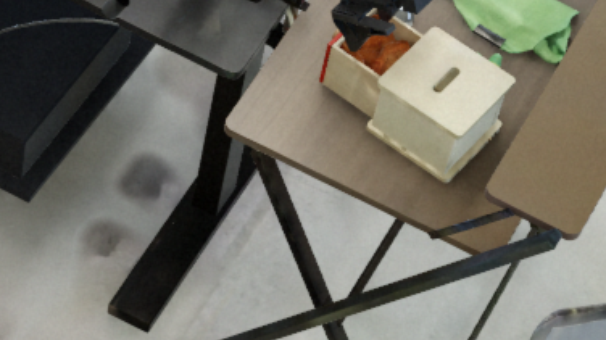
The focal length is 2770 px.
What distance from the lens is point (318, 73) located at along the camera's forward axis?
411.8 cm

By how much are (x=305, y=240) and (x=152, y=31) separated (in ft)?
1.280

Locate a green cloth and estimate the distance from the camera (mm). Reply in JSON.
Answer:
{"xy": [514, 24], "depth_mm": 4205}

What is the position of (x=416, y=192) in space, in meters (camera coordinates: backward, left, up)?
(-4.008, -0.164, -0.033)

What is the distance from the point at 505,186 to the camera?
3874 mm

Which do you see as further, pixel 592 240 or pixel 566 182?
pixel 592 240

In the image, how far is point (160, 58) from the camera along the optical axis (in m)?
5.017

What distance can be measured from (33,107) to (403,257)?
716 mm

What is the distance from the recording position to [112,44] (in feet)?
15.450

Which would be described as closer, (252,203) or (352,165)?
(352,165)

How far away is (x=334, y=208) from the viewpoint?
4866 millimetres

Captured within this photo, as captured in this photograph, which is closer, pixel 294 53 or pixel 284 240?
pixel 294 53

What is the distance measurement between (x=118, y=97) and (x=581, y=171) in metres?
1.272

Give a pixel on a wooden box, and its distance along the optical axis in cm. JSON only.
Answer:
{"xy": [455, 82], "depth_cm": 399.9}

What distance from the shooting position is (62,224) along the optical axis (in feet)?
15.633

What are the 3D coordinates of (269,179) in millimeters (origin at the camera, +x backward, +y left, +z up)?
(-4068, 48, -14)

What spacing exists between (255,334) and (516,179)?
62.4cm

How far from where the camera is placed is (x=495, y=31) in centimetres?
421.2

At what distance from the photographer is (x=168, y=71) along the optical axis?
500.2cm
